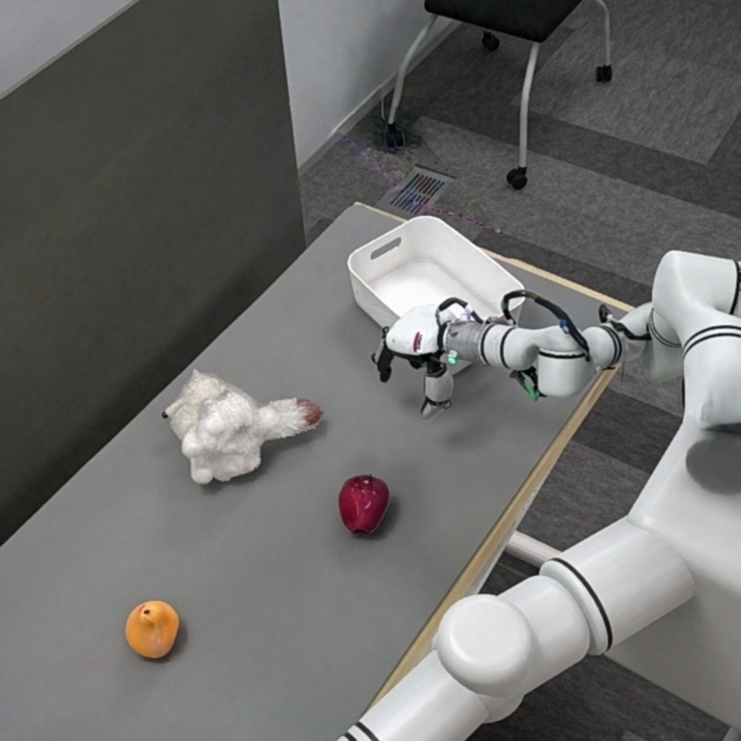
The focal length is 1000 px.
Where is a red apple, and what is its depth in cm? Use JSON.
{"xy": [361, 506], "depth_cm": 142.3}
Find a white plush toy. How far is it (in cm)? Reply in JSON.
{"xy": [209, 431], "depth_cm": 144.5}
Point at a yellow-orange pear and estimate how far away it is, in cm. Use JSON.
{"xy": [146, 626], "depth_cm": 129.9}
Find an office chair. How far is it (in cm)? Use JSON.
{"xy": [539, 25], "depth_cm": 297.3}
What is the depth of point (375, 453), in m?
1.56
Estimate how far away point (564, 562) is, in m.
0.92
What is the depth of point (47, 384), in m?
1.68
